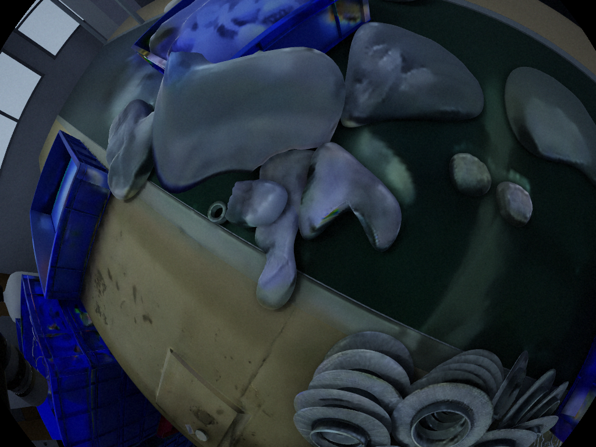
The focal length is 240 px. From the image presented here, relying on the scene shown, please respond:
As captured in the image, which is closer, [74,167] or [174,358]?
[174,358]

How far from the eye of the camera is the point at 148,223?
419 millimetres

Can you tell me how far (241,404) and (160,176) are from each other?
35.3 cm

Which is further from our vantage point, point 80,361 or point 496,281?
point 80,361

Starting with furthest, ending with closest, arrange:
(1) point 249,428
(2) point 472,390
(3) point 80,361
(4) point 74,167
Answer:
(4) point 74,167, (3) point 80,361, (1) point 249,428, (2) point 472,390

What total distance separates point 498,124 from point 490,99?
5.6cm

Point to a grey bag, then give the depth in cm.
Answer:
(289, 112), 27.2 cm

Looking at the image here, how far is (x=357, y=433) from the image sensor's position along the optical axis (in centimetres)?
18.4

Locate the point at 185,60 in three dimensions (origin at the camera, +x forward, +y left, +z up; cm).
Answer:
(25.4, 15.9, 23.0)

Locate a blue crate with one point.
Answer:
(65,210)

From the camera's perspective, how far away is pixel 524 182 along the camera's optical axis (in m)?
0.242

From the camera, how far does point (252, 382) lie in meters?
0.297

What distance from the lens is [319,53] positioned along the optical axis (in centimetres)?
24.8

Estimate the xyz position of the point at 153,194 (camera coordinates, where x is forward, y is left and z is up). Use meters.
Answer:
(0.430, 0.300, 0.061)

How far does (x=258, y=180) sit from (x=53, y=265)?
610 mm

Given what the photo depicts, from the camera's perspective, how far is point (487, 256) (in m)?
0.247

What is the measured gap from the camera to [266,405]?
0.283 m

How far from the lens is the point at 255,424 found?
0.280 metres

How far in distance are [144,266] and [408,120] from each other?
545 mm
